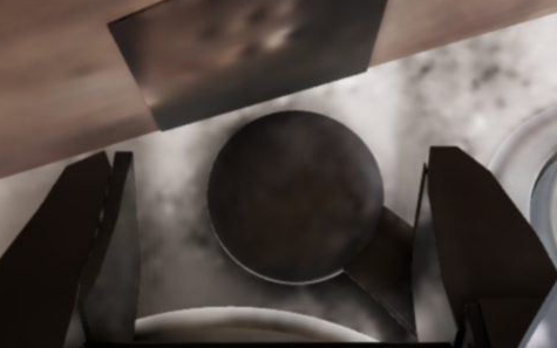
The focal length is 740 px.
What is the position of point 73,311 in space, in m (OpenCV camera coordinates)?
(-0.028, 0.018, 0.102)

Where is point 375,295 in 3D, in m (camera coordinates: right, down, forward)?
(0.019, 0.023, 0.144)

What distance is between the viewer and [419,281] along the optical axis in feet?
0.427

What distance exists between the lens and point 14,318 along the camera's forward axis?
101mm

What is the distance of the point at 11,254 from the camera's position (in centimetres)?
11.0

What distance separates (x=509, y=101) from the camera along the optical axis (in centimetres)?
16.2

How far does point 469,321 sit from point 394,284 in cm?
4.2

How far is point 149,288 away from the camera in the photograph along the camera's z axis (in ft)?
0.493

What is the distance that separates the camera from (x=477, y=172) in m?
0.128

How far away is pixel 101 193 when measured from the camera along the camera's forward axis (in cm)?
12.1

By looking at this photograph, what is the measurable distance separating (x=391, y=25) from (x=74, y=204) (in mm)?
69

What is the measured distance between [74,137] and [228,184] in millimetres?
32

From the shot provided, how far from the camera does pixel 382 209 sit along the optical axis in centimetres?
14.9
